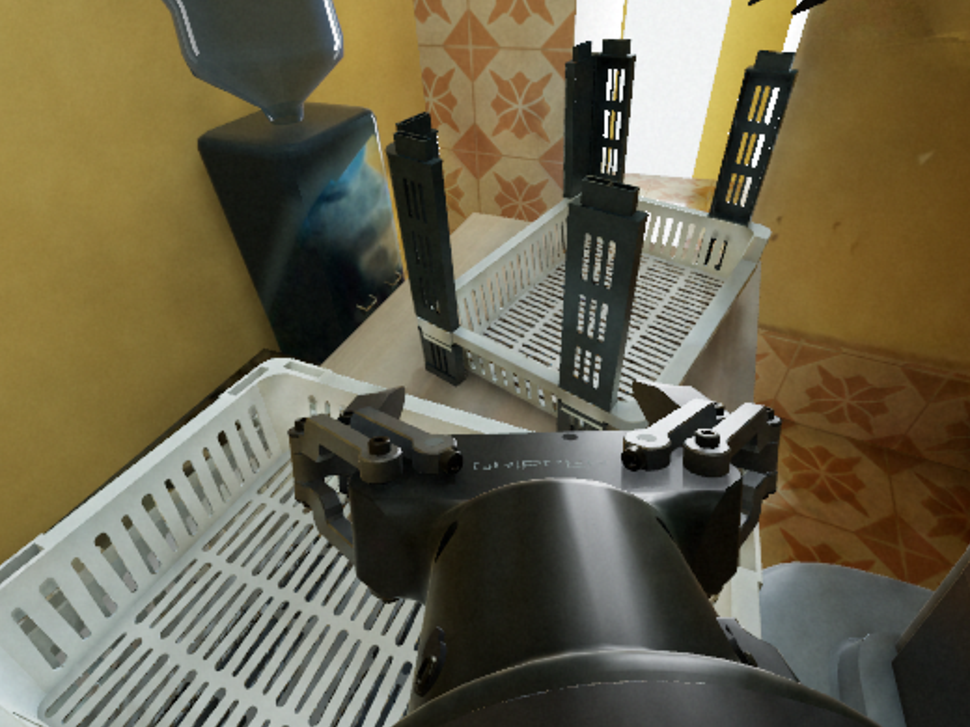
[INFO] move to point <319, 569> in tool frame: 14.1 centimeters to the left, 18.6 centimeters down, 11.0 centimeters forward
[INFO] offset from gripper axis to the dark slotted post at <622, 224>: 7.8 centimeters to the right, 7.3 centimeters up
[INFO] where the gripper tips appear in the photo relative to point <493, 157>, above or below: below
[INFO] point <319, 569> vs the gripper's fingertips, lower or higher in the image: lower
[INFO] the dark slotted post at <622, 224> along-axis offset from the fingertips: 12.0 centimeters
